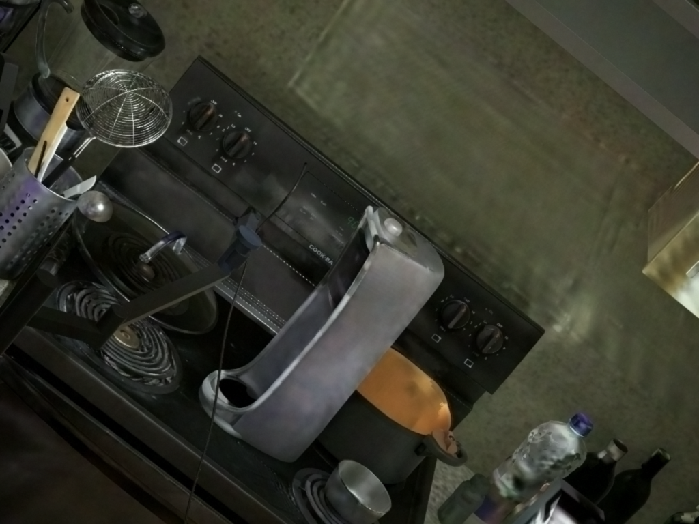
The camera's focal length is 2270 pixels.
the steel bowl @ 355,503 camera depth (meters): 3.53
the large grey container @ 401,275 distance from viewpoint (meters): 3.43
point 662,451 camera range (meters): 4.02
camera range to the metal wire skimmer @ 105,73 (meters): 3.62
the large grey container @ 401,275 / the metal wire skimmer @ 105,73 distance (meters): 0.60
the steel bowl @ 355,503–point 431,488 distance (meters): 0.34
